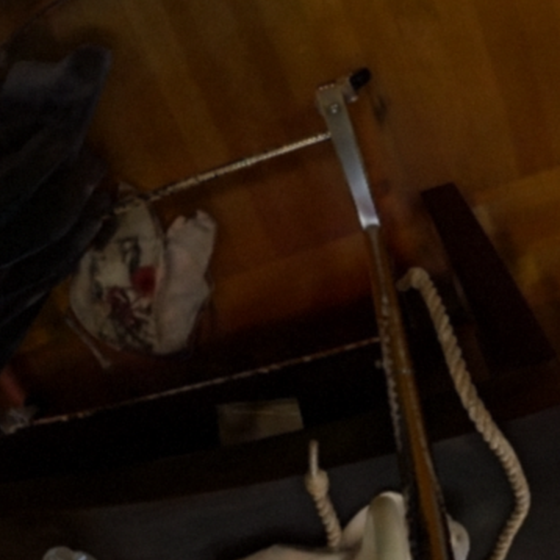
I want to know how far the rope near (423, 285) is from the camera.
Answer:
Approximately 17.6 inches.
The rope near (423, 285) to the crumpled patterned cloth near (129, 271), how far?
Answer:
Approximately 19.0 inches.
From where this photo was taken, how far away is the crumpled patterned cloth near (129, 271)?
Answer:
Approximately 31.4 inches.
What's the camera's distance to the spot at pixel (216, 30)?
Answer:
Approximately 26.4 inches.
Quick check: how far is the spot at pixel (160, 387) from the spot at pixel (132, 147)?
Answer:
Approximately 16.7 inches.
i need the depth for the spot at pixel (218, 247)
Answer:
Approximately 32.4 inches.
